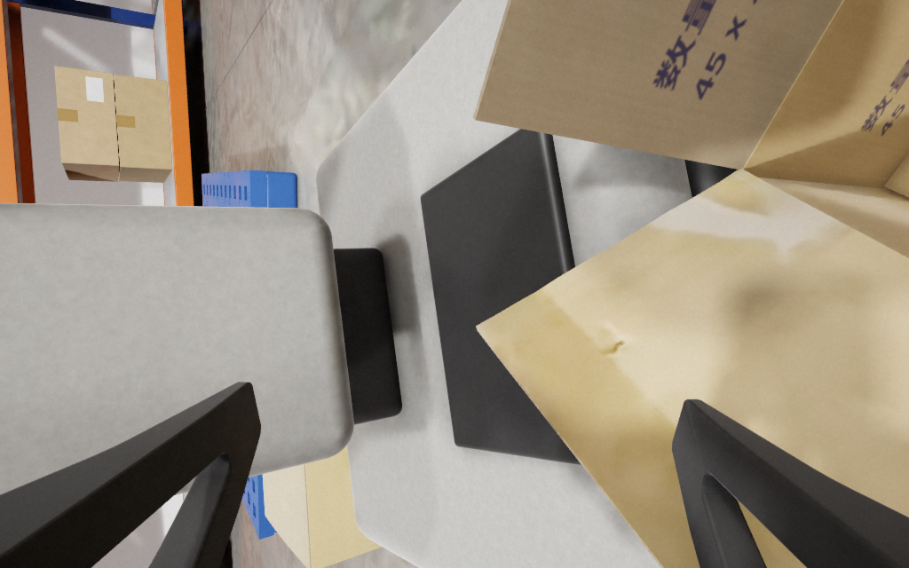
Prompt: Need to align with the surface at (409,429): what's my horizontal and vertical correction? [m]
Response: 0.053 meters left and 0.269 meters down

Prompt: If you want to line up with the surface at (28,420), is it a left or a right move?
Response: Left

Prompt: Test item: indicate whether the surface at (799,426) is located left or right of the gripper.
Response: Right

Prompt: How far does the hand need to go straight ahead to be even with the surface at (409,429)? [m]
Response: ~0.269 meters

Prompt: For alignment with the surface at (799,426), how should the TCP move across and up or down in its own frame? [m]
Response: 0.105 meters right and 0.043 meters down

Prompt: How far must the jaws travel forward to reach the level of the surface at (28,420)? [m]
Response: ~0.101 meters

